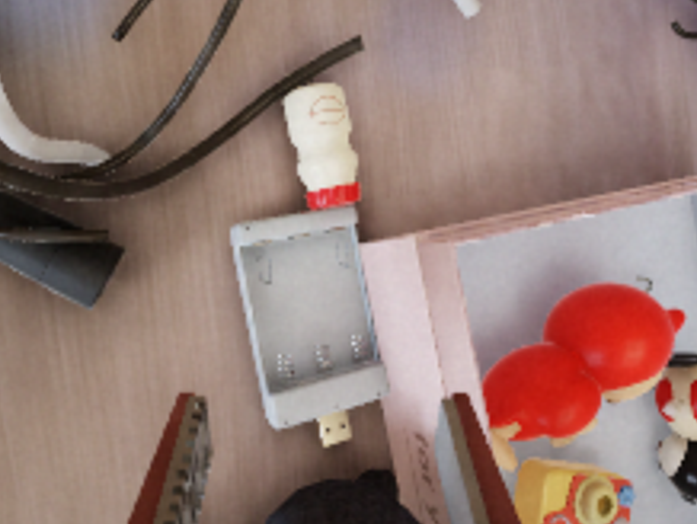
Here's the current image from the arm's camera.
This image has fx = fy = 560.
> Find how much deeper the surface at (519,135) is than the small gray battery charger at (298,285) in this image. Use mm.
53
> How far away from the viewer does the red figure keychain at (625,343) sit, in mm?
220
> Measure the straight-line distance from the red figure keychain at (625,343) to the small gray battery charger at (298,285). Use mm.
125
> Does the surface at (430,301) appear deeper in the image than the small figure keychain at (685,400)?
No.
> Which is closer: the surface at (334,426), the surface at (11,135)?
surface at (11,135)
> Between the small figure keychain at (685,400) and the surface at (596,273), how far is it, in mm?
69
> Is the surface at (596,273) set back farther from the camera than the surface at (330,91)?
Yes.
> what depth is the surface at (209,202) at
Use mm.
209
